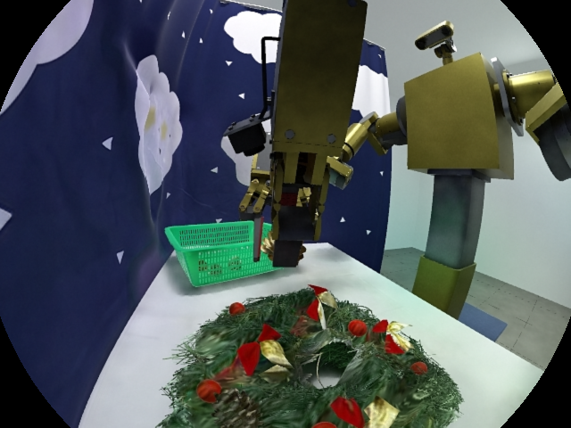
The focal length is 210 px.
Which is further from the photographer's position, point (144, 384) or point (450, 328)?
point (450, 328)

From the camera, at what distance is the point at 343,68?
0.084m

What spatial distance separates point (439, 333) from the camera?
0.875 feet

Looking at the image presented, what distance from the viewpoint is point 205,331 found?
218 millimetres

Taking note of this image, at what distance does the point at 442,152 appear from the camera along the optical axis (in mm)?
410

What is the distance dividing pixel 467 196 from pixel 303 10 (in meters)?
0.520

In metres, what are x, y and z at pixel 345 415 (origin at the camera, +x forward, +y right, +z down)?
(0.100, 0.045, 0.151)

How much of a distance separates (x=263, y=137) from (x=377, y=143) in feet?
2.521

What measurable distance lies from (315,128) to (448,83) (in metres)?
0.556

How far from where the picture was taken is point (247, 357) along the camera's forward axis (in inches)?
6.24

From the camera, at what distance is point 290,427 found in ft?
0.325

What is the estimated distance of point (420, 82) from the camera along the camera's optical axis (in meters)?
0.438

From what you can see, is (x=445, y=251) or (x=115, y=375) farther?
(x=445, y=251)

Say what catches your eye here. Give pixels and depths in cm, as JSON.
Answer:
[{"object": "red berry", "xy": [208, 396], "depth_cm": 11.8}, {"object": "green plastic basket", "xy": [191, 259], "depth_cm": 40.3}, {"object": "pine cone", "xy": [235, 404], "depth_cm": 10.6}]

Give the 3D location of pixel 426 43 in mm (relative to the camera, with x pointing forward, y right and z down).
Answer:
(385, 440, -531)

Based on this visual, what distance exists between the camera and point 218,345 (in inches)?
7.83

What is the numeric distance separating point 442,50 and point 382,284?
0.741 meters

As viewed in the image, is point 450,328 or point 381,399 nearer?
point 381,399
